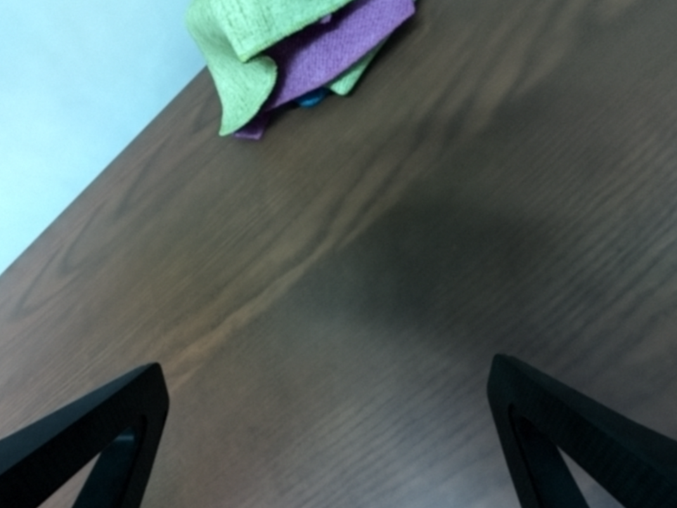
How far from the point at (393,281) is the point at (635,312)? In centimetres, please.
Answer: 12.3
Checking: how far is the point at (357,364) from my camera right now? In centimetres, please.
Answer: 21.6
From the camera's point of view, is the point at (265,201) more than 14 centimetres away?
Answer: yes
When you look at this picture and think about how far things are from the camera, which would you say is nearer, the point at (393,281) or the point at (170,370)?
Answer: point at (393,281)
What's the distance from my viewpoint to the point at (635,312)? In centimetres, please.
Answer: 16.3
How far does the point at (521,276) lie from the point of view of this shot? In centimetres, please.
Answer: 19.1
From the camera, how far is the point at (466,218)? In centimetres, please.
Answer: 21.6
